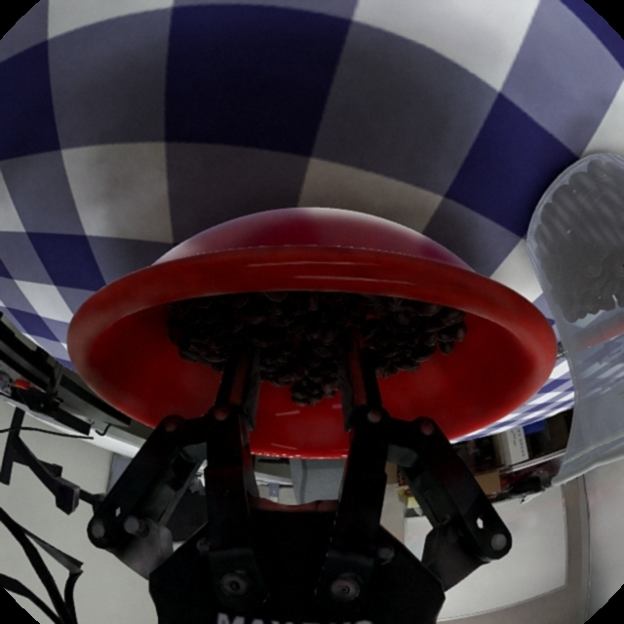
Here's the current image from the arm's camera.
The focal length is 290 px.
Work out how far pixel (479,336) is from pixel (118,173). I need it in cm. 13.9 centimetres
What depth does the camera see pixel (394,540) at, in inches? 2.4 inches
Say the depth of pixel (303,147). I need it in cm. 7.0 centimetres
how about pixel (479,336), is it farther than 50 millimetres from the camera Yep
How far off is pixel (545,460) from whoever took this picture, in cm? 111.9 centimetres
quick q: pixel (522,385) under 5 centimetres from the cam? Nope
